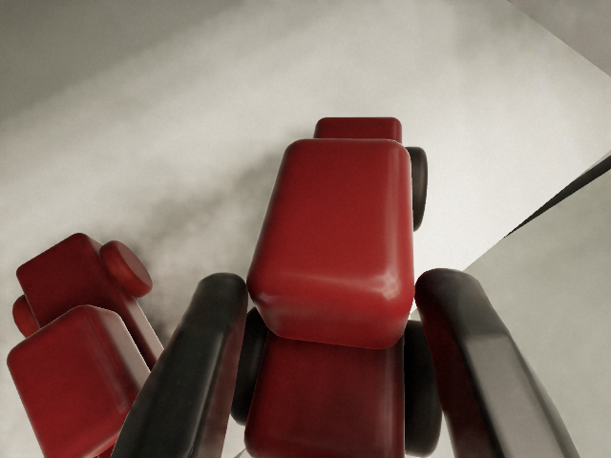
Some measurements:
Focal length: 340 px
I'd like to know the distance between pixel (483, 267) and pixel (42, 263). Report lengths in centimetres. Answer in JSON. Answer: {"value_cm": 49.6}
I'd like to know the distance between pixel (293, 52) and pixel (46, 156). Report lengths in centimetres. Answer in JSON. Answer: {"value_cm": 19.7}
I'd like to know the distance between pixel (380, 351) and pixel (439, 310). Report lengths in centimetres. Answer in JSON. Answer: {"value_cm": 3.2}
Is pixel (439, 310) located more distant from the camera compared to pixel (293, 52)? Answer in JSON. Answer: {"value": false}
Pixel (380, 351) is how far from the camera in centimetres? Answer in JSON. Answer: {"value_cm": 11.0}
